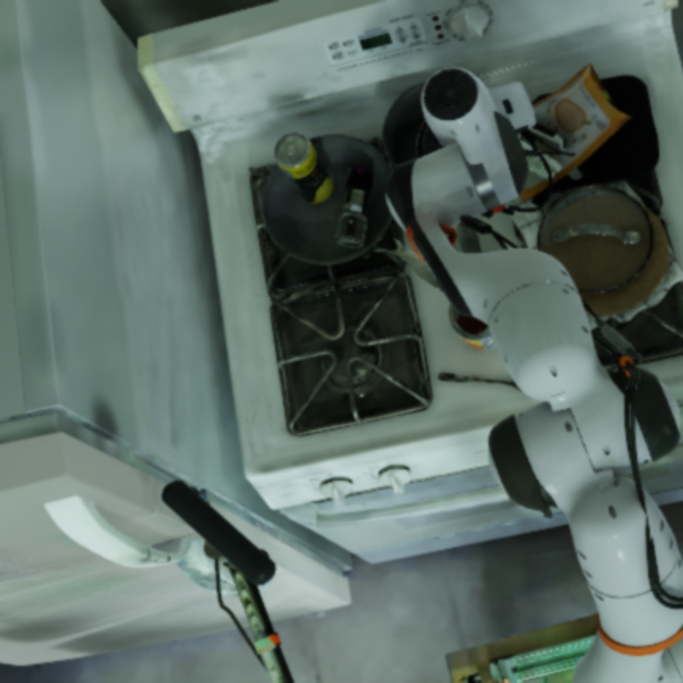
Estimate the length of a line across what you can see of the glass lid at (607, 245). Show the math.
Actual span ≈ 16.5 cm
Edges: (559, 197), (638, 276)
Apparent span = √((638 − 559)² + (276 − 197)²) = 112 px
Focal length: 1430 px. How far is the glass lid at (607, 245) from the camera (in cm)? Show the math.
Depth = focal length × actual span / apparent span = 1430 × 16.5 / 112 = 210.7 cm
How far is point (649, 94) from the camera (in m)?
2.16
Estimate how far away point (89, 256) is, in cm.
172.2
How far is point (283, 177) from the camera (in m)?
2.17
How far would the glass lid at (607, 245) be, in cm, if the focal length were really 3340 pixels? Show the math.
Depth = focal length × actual span / apparent span = 3340 × 16.5 / 112 = 492.1 cm
